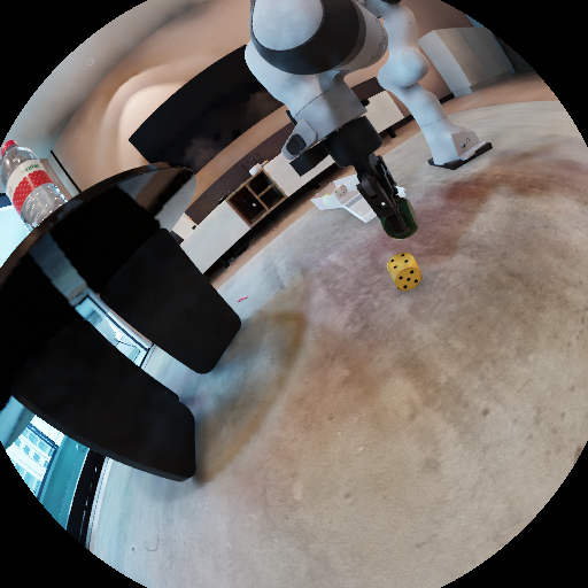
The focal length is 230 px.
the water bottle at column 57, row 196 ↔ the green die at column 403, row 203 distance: 450 mm
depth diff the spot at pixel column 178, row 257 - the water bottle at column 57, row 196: 465 mm
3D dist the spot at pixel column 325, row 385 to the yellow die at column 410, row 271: 227 mm
